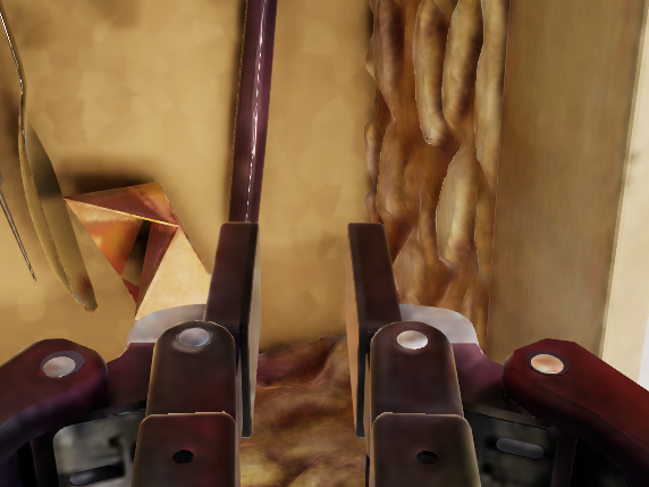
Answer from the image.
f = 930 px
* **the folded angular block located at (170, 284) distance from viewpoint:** 9.7 in
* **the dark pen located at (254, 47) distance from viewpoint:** 9.5 in
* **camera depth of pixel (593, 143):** 6.9 in
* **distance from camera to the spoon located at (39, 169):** 9.4 in
